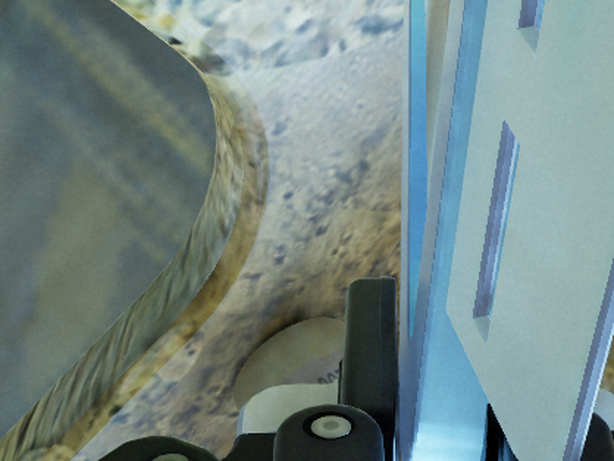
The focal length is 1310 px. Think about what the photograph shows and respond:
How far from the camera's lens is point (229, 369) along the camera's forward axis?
546mm

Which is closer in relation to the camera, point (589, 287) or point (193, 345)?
point (589, 287)

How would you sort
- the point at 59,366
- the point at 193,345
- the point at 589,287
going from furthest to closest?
the point at 59,366 > the point at 193,345 > the point at 589,287

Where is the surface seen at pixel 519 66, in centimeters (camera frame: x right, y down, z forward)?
(1.8, -1.4, 11.2)

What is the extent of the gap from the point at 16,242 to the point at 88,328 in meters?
0.060

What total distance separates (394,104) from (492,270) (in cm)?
36.7

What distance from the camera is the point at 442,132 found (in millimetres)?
136

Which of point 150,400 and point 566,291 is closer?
point 566,291

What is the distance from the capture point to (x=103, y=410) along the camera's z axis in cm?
52.4

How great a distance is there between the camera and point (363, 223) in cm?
52.9

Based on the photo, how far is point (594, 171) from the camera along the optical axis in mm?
100

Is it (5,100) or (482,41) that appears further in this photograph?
(5,100)

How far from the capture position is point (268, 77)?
451 mm

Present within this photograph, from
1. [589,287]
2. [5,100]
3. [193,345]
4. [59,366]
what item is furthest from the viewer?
[5,100]

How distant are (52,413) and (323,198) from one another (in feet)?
0.464

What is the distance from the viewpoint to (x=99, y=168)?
0.595m

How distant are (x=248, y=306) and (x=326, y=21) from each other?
13.1cm

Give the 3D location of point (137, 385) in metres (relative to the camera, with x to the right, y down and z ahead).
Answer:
(-0.067, 0.062, 0.523)

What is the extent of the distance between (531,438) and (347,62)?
35.3 centimetres

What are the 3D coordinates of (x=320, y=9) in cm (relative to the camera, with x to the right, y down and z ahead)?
(0.5, -7.4, 44.4)

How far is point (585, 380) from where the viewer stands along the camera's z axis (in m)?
0.108

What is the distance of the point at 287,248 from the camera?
51.5 cm
